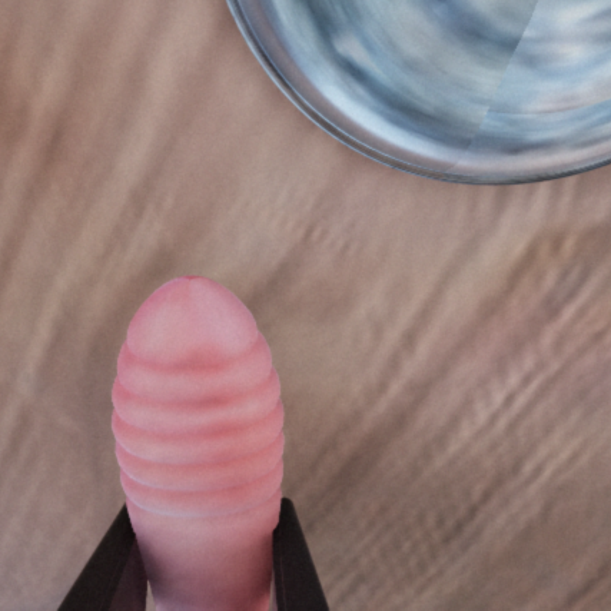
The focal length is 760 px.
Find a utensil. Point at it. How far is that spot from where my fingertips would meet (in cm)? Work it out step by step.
Where the fingertips would meet: at (216, 529), depth ≈ 11.9 cm
Utensil: at (213, 452), depth ≈ 9.5 cm
Ahead = object depth - fingertip depth = 9.5 - 11.9 = -2.4 cm
Right of the fingertips ≈ 0.2 cm
Down from the fingertips ≈ -1.8 cm
Straight-line distance = √(ahead² + right² + down²) = √((-2.4)² + 0.2² + (-1.8)²) = 3.0 cm
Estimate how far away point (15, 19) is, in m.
0.113
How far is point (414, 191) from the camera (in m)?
0.130
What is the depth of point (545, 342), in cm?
14.9
